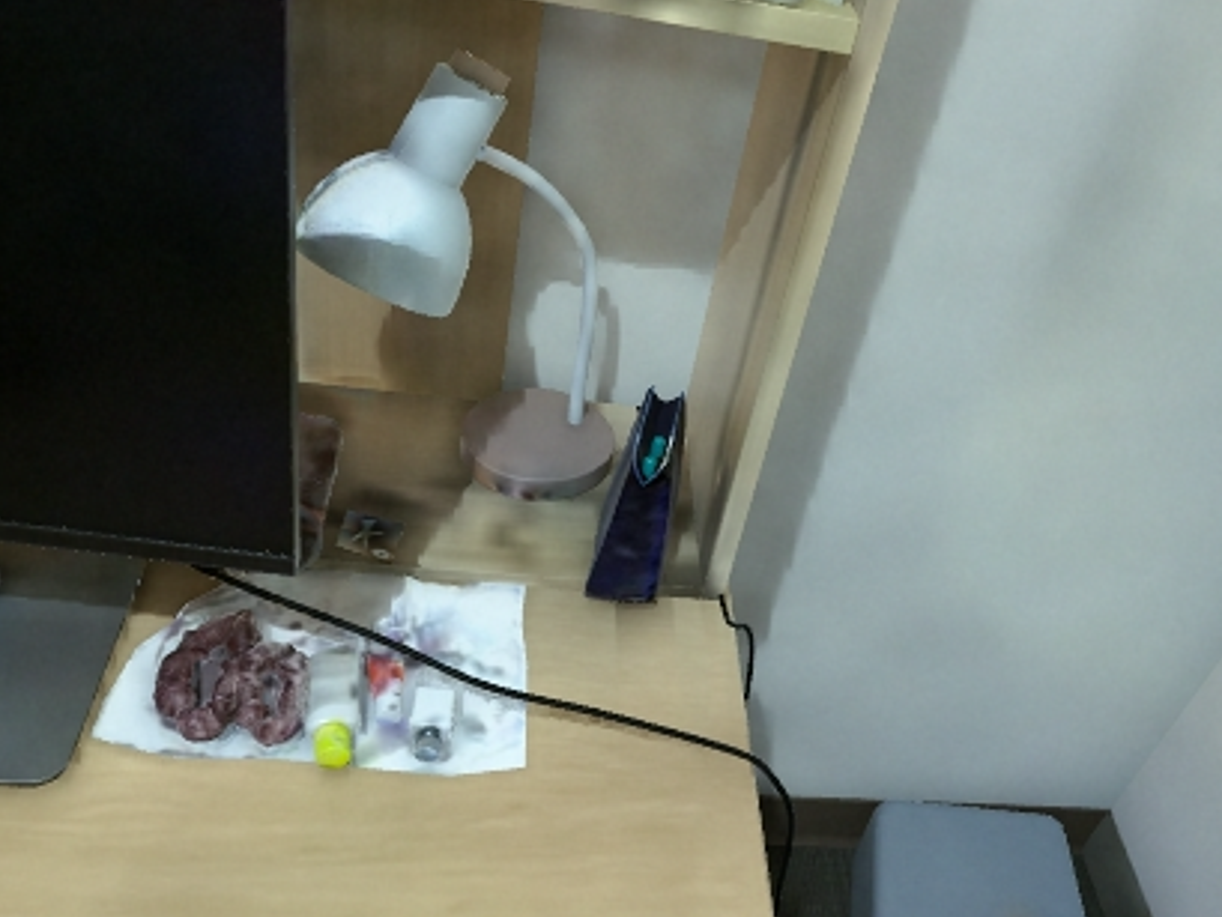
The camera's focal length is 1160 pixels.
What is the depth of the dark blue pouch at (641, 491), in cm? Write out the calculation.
Real span ~ 16.8 cm
Opposite edges: (619, 599), (661, 400)
Apparent span = sqrt((661 - 619)**2 + (599 - 400)**2) = 203 px
Depth = focal length * real span / apparent span = 1160 * 16.8 / 203 = 96.0 cm
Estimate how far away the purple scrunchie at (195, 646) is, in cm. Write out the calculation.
Real span ~ 5.3 cm
Opposite edges: (163, 657), (235, 681)
Apparent span = sqrt((235 - 163)**2 + (681 - 657)**2) = 76 px
Depth = focal length * real span / apparent span = 1160 * 5.3 / 76 = 80.9 cm
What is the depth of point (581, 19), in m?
0.90
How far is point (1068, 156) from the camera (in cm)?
101.8
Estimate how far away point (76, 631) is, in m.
0.82
